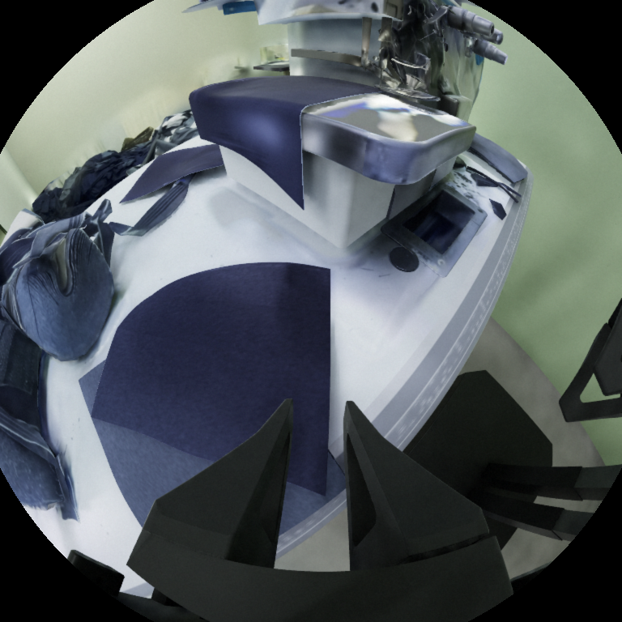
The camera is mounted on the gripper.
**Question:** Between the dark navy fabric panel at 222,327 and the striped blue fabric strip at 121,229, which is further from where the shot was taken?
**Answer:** The striped blue fabric strip.

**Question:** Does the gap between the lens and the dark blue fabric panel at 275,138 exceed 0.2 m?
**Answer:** Nope.

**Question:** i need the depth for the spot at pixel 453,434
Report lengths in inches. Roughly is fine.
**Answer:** Approximately 21 in.

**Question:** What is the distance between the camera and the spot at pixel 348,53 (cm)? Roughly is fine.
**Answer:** Approximately 11 cm.

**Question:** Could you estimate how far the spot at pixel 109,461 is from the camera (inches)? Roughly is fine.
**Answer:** Approximately 4 in.

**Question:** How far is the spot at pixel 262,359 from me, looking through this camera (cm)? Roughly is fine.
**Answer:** Approximately 14 cm.

